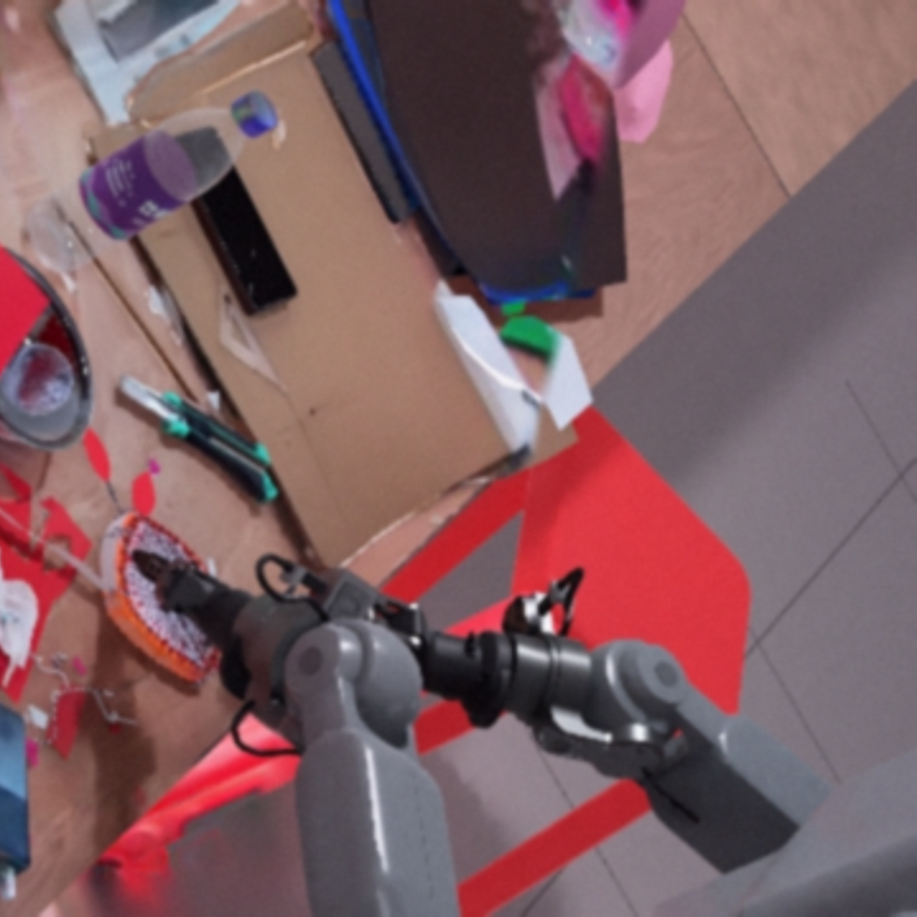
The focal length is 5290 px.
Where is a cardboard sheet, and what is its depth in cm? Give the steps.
Location: (421, 424)
Edges: (198, 51), (444, 491)
Size in pixels = sqrt((444 - 198)^2 + (491 - 51)^2) = 504 px
Physical size ≈ 42.5 cm
Depth = focal length * physical size / size in pixels = 5290 * 42.5 / 504 = 446.1 cm
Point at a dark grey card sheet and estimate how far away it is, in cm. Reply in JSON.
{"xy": [543, 136], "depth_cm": 479.5}
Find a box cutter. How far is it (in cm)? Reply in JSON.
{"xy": [171, 413], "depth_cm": 416.7}
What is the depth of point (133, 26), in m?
4.383
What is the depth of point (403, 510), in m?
4.403
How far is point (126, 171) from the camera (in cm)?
407.9
